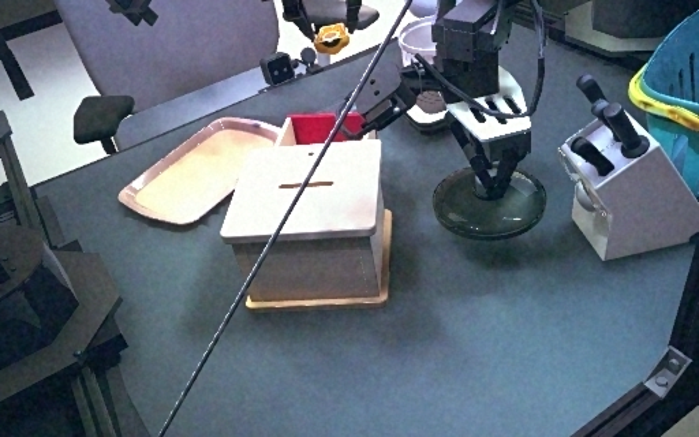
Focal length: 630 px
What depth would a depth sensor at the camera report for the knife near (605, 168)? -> 564 mm
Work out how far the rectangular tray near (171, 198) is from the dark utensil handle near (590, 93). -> 535 mm
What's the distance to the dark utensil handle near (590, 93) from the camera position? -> 578 mm
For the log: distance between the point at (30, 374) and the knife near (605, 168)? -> 561 mm
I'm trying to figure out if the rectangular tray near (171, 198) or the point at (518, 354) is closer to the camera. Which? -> the point at (518, 354)
